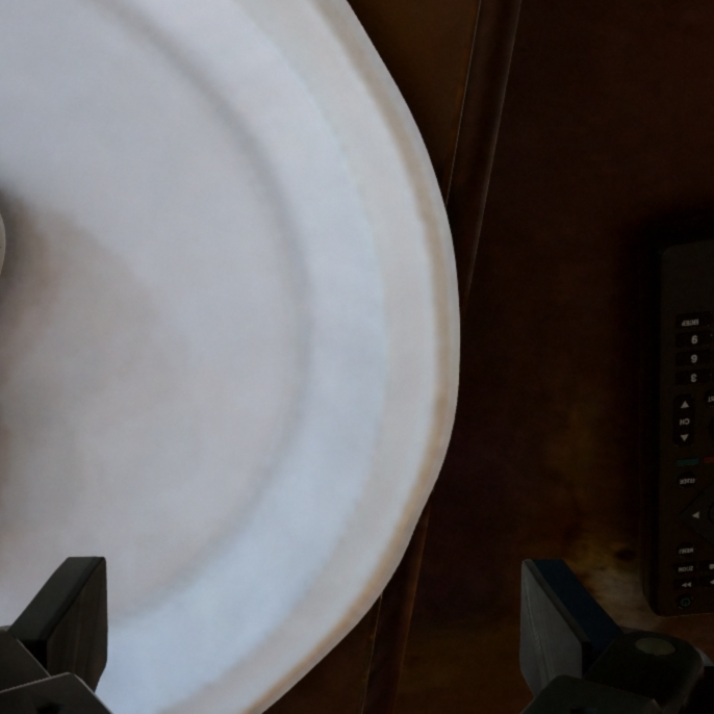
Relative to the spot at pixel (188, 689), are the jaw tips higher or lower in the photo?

higher

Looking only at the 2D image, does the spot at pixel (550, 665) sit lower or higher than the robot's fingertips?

lower

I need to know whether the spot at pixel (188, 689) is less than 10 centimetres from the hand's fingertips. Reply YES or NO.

YES

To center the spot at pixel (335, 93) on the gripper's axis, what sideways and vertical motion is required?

0.4 centimetres to the right / 9.8 centimetres up

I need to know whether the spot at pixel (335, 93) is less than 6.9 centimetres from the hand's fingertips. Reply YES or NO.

NO

